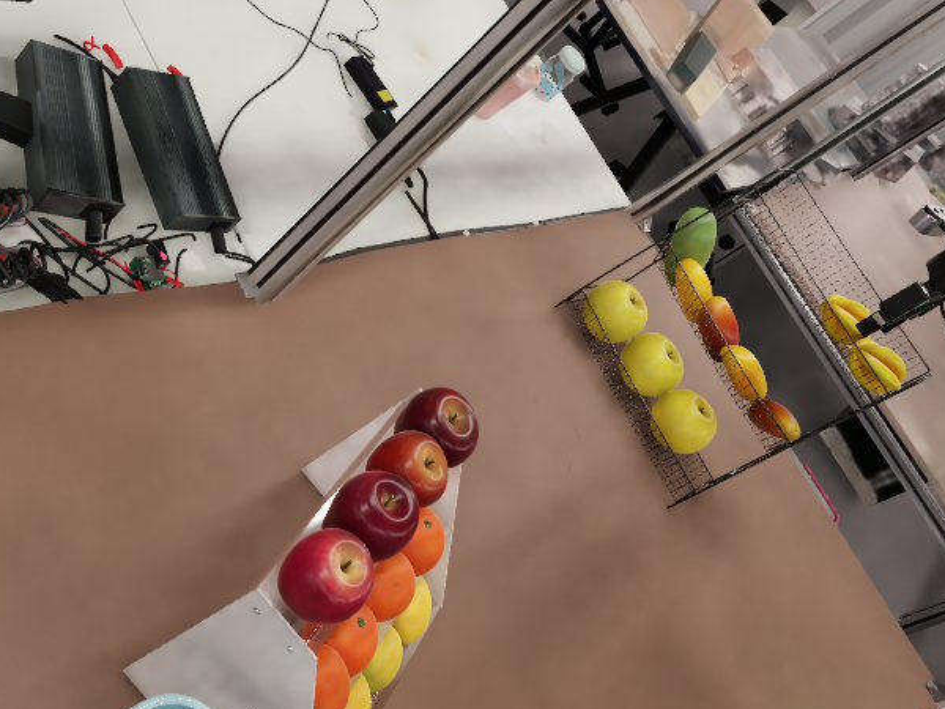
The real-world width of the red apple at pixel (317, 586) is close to 3.3 in.
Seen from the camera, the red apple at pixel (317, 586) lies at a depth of 35.2 in.
